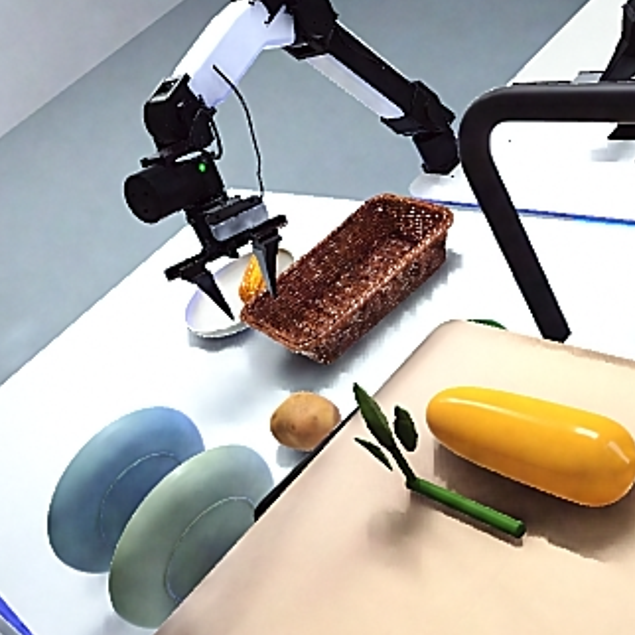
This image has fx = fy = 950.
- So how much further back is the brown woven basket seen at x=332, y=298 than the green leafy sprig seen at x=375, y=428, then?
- I'd say 83.8 cm.
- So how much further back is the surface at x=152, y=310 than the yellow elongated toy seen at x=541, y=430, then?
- I'd say 116.7 cm.
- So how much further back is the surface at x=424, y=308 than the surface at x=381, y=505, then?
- I'd say 72.6 cm.
